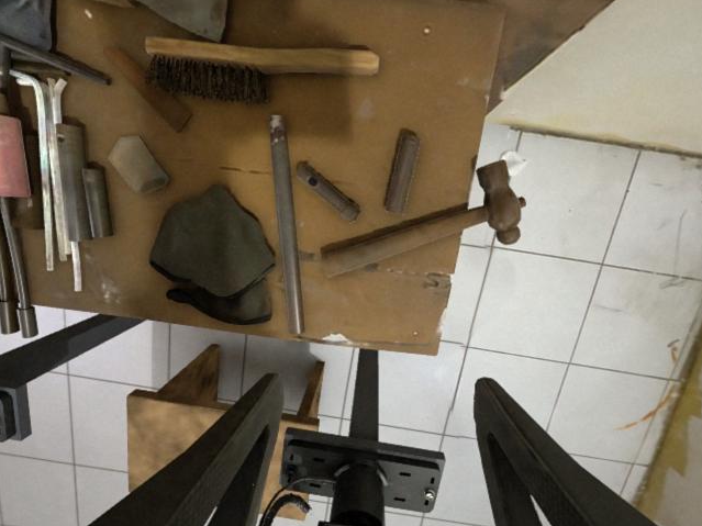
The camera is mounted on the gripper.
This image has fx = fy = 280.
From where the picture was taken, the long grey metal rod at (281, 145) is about 11in away.
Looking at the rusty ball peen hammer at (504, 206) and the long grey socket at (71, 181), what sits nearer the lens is the rusty ball peen hammer.
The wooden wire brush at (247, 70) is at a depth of 10in.
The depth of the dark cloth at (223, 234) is 12in.
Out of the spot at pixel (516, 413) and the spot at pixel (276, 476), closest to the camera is the spot at pixel (516, 413).
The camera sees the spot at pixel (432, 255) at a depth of 12in.
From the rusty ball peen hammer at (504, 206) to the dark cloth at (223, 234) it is 11in.
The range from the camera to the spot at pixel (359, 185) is 11in.
